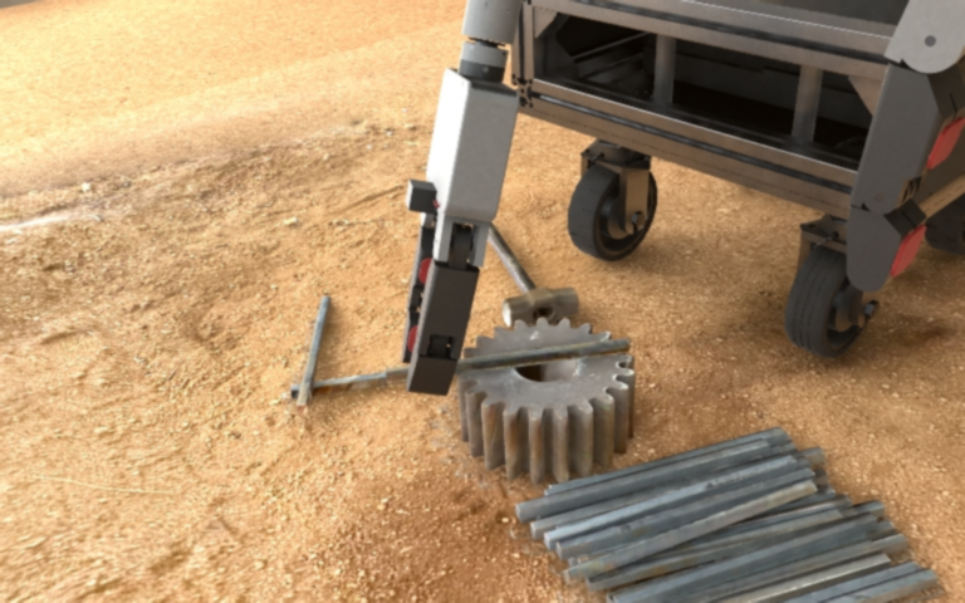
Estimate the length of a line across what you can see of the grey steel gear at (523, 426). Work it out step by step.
True size ≈ 17.7 cm
Edges: (461, 434), (634, 412)
Size in pixels = √((634 − 461)² + (434 − 412)²) = 174 px
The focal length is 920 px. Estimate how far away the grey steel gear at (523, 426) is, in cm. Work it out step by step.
Distance from the camera = focal length × true size ÷ size in pixels = 920 × 17.7 ÷ 174 = 93.6 cm
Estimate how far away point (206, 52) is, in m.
2.243
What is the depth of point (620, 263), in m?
1.259
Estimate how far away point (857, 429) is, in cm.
94.3
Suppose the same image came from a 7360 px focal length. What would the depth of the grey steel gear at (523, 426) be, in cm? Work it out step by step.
Distance from the camera = focal length × true size ÷ size in pixels = 7360 × 17.7 ÷ 174 = 748.7 cm
